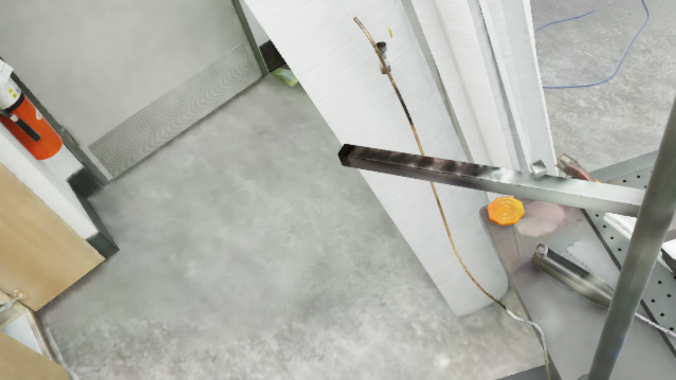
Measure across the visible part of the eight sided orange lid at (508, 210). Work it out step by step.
Physical size ≈ 6.3 cm
Opposite edges: (488, 213), (523, 208)
Apparent size = √((523 − 488)² + (213 − 208)²) = 35 px
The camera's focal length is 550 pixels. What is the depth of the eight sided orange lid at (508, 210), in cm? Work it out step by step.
Depth = focal length × physical size ÷ apparent size = 550 × 6.3 ÷ 35 = 99.0 cm
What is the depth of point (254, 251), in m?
2.172
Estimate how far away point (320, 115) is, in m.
2.509
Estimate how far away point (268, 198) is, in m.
2.306
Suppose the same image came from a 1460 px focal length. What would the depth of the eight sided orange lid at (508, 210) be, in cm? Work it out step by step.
Depth = focal length × physical size ÷ apparent size = 1460 × 6.3 ÷ 35 = 262.8 cm
